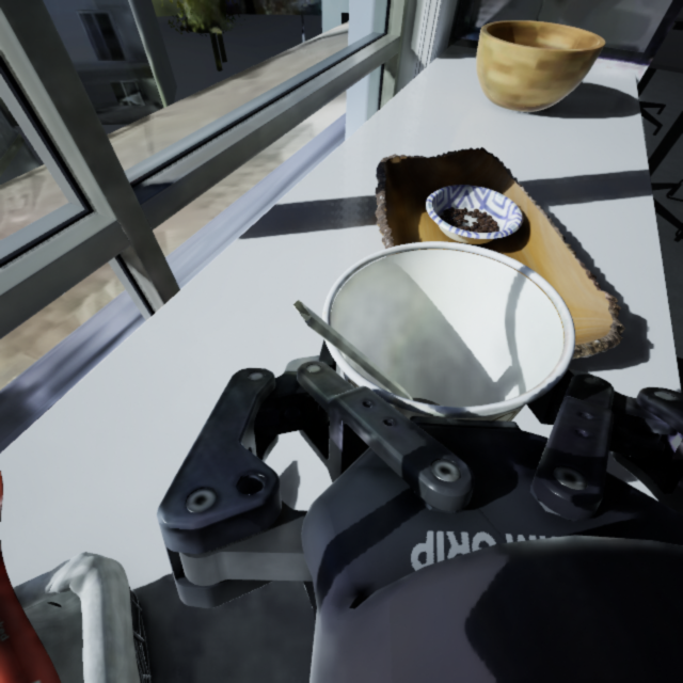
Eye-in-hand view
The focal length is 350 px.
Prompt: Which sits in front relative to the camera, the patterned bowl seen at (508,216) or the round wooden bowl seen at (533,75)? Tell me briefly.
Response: The patterned bowl is the nearer one.

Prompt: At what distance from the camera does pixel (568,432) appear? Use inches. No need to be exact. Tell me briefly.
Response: 3 in, roughly.

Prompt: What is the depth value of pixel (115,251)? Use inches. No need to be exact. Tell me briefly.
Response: Looks like 21 in.

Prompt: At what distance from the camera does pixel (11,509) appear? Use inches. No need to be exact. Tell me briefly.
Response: It's 13 in away.

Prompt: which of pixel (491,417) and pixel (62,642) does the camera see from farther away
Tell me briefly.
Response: Pixel (62,642) sits farther back.

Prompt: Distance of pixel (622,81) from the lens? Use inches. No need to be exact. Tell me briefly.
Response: Estimated at 44 in.

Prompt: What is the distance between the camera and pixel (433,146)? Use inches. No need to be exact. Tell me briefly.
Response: Looks like 32 in.

